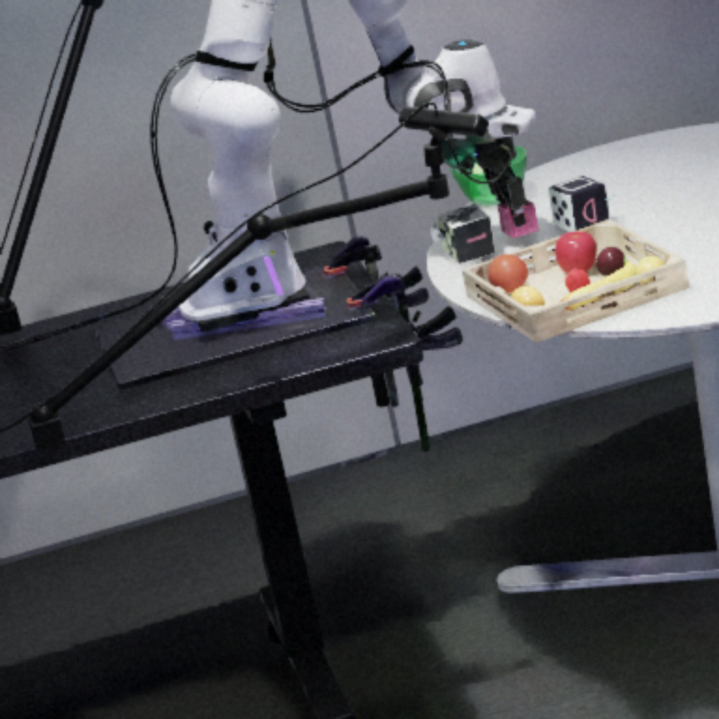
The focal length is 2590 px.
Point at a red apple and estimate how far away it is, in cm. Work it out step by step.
Location: (573, 246)
Opposite edges: (554, 253), (597, 249)
Size in pixels = sqrt((597 - 554)**2 + (253 - 249)**2) = 43 px
Actual size ~ 7.5 cm
Depth = focal length * actual size / size in pixels = 2590 * 7.5 / 43 = 451.7 cm
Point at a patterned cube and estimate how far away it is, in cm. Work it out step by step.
Location: (469, 229)
Opposite edges: (455, 210), (472, 260)
Size in pixels = sqrt((472 - 455)**2 + (260 - 210)**2) = 53 px
Actual size ~ 9.9 cm
Depth = focal length * actual size / size in pixels = 2590 * 9.9 / 53 = 483.8 cm
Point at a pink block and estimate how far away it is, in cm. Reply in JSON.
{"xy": [528, 225], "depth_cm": 477.2}
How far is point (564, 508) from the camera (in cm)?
543.6
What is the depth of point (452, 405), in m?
5.836
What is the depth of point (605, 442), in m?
5.690
